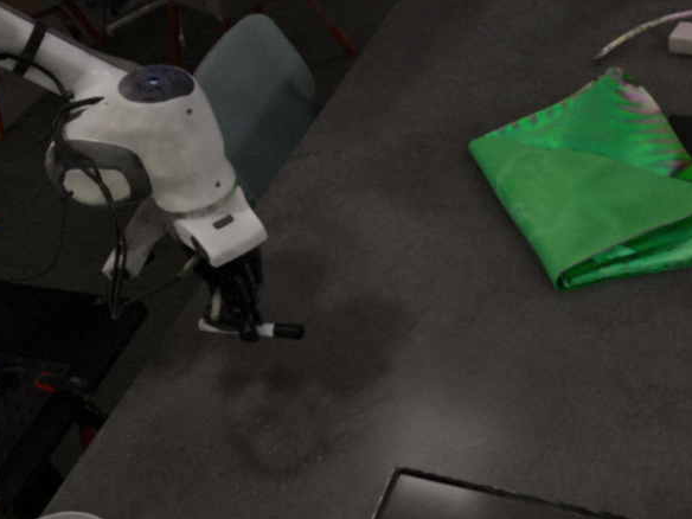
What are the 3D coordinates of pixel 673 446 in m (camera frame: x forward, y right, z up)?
(0.907, 0.325, -0.185)

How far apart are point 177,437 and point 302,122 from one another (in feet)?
3.83

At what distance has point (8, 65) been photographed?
0.95 m

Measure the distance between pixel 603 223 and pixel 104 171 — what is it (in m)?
0.60

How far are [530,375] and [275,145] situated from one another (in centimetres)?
110.5

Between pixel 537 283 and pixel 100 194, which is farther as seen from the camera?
pixel 537 283

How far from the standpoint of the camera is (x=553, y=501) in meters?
0.89

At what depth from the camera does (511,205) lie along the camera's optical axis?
119.7cm

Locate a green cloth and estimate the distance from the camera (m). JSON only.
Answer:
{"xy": [644, 200], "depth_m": 1.128}

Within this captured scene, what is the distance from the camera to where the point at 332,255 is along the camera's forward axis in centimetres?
123.8

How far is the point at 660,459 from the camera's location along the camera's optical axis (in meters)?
0.90

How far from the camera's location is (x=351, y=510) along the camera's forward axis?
36.78 inches

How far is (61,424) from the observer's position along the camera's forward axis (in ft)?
4.19

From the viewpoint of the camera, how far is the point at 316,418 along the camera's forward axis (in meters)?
1.03

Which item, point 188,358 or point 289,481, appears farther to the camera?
point 188,358

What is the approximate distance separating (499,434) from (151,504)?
0.39 metres

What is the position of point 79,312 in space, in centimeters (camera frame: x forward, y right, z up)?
(145.6, -43.0, -8.5)

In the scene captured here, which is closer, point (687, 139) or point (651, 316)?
point (651, 316)
